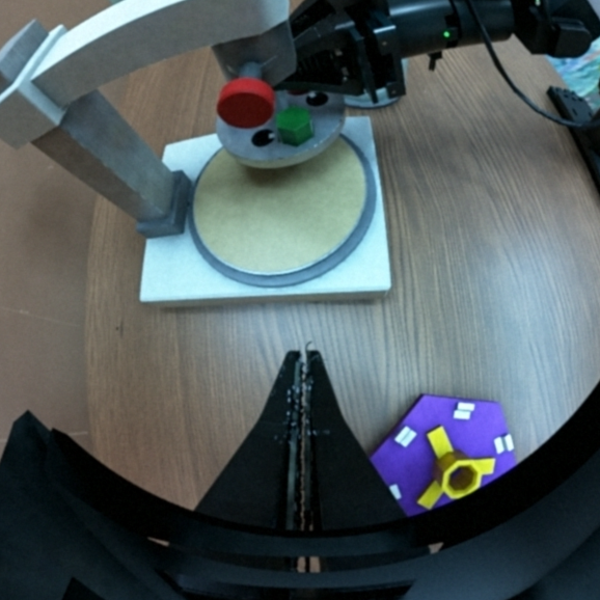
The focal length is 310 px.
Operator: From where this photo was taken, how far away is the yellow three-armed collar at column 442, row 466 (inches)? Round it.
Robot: 9
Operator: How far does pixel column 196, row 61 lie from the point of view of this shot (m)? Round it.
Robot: 0.43
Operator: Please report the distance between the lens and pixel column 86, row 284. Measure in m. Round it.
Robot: 0.37
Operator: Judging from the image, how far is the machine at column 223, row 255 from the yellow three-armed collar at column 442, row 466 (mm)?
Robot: 270
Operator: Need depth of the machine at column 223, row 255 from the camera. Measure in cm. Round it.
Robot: 28
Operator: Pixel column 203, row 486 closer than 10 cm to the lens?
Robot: no
